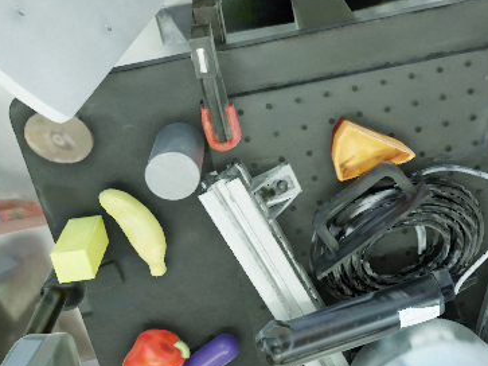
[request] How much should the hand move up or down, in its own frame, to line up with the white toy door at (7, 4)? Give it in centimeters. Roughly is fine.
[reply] down 3
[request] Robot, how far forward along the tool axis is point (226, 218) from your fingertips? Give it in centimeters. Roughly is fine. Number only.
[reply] 37
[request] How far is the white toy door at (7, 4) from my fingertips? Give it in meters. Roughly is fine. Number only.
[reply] 0.40
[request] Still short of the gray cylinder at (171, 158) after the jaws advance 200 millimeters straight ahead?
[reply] yes
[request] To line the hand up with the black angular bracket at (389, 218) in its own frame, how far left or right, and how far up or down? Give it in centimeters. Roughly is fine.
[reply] right 4, then down 22
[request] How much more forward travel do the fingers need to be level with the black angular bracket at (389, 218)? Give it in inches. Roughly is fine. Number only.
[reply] 14
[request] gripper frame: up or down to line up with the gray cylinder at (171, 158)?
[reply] down
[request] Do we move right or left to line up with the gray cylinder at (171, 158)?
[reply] left
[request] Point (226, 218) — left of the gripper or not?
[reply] yes
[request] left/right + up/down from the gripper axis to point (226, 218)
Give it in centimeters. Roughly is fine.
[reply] left 10, then down 22
